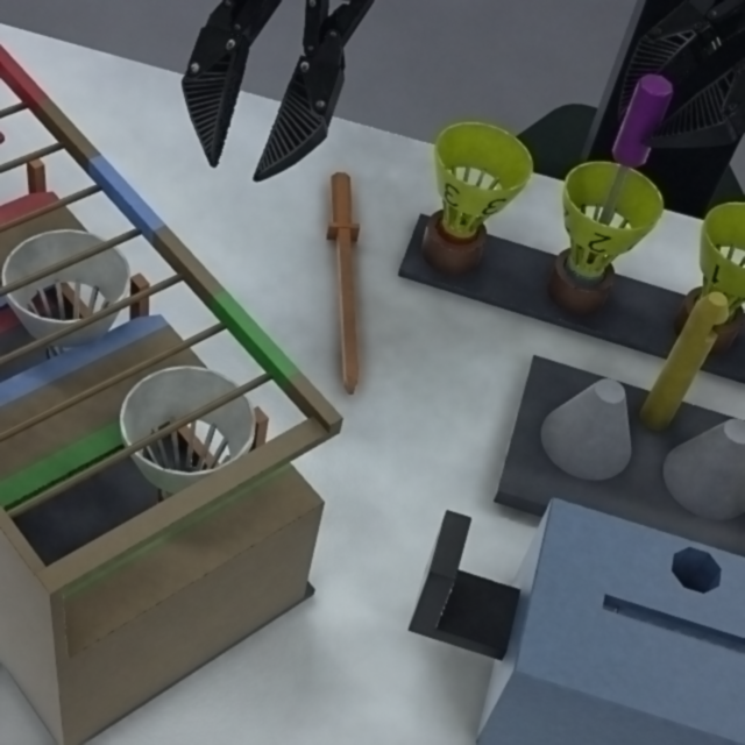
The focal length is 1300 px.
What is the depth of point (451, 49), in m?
2.335
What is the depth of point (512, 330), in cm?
89.2
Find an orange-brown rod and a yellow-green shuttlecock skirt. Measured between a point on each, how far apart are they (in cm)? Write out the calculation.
Orange-brown rod: pixel (341, 194), depth: about 92.8 cm
Yellow-green shuttlecock skirt: pixel (495, 150), depth: about 87.6 cm
Difference in the image plane: about 10.7 cm
Depth difference = 92.8 - 87.6 = 5.2 cm
Total distance = sqrt(difference in the image plane^2 + depth difference^2) = sqrt(10.7^2 + 5.2^2) = 11.9 cm
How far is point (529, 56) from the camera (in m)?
2.356
